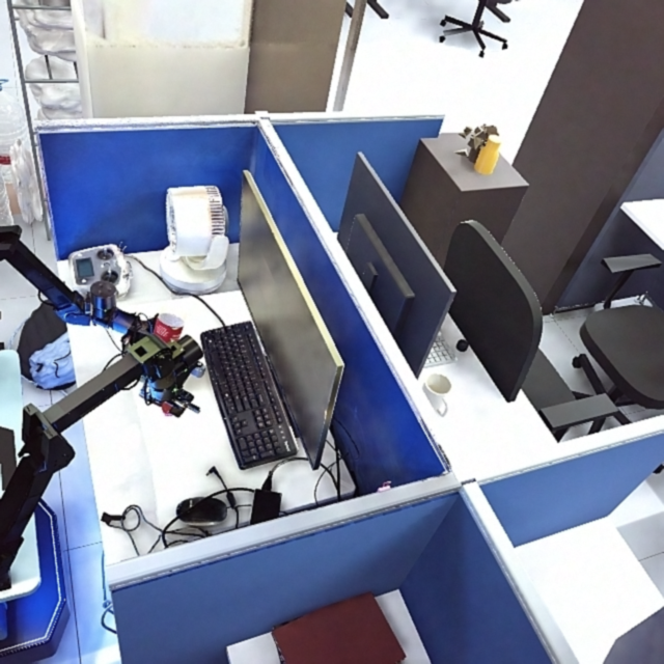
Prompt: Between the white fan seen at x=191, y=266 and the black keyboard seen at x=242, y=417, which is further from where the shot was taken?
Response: white fan

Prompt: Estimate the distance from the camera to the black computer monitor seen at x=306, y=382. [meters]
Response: 1.4

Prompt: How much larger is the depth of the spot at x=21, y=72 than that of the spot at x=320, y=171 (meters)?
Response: 0.4

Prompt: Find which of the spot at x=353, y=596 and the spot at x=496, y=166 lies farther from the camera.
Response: spot at x=496, y=166

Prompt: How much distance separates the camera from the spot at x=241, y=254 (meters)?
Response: 1.7

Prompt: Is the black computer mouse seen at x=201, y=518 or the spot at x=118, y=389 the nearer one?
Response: spot at x=118, y=389

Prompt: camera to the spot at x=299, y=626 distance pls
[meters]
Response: 1.3

